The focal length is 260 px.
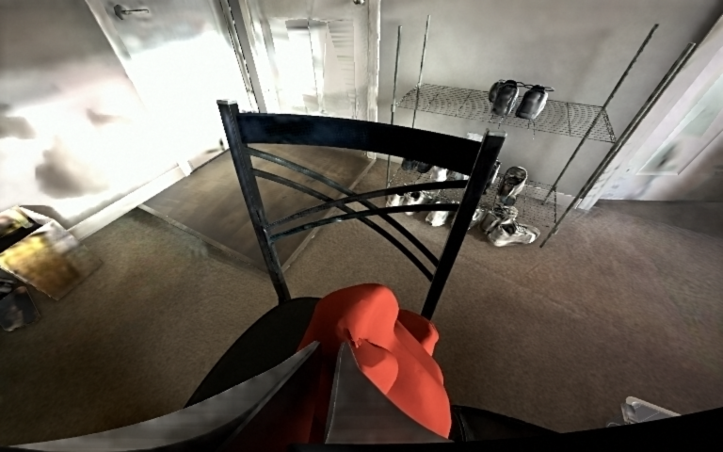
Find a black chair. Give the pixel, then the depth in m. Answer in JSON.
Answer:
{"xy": [473, 161], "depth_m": 0.383}

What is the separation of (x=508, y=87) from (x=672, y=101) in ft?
2.466

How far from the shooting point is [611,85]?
122.2 centimetres

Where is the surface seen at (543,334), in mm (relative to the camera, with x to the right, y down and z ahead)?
(741, 442, 1063)

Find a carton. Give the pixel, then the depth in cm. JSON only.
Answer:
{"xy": [57, 267], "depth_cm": 119.1}

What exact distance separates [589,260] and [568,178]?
51.4cm

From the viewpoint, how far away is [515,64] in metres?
1.341

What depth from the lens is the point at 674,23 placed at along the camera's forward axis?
1030mm

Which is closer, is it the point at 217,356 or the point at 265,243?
the point at 265,243

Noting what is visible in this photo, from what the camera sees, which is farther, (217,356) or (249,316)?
(249,316)

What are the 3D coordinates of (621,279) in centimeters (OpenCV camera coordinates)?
(124.0, 25.3, 124.4)

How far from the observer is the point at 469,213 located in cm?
41.3

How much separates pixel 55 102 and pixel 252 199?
1.544 meters

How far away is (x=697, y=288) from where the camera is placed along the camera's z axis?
3.943 ft

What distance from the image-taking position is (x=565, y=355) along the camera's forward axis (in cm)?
100.5

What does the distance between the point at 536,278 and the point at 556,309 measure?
0.531 ft

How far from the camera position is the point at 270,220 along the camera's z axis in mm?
1574

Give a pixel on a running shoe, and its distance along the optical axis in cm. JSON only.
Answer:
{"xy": [504, 236], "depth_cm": 135.7}

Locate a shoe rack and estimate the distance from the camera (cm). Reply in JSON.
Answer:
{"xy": [644, 106], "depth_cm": 87.1}

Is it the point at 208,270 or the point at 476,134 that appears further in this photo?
the point at 476,134

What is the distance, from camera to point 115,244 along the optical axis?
146.0 cm
